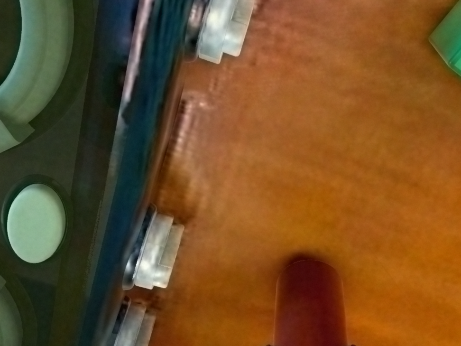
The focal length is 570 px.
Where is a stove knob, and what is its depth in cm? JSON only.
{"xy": [162, 252], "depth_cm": 20.4}
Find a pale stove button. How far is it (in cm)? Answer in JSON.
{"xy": [41, 222], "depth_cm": 17.7}
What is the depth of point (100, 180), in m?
0.172
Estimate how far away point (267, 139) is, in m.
0.213
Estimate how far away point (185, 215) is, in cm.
22.9
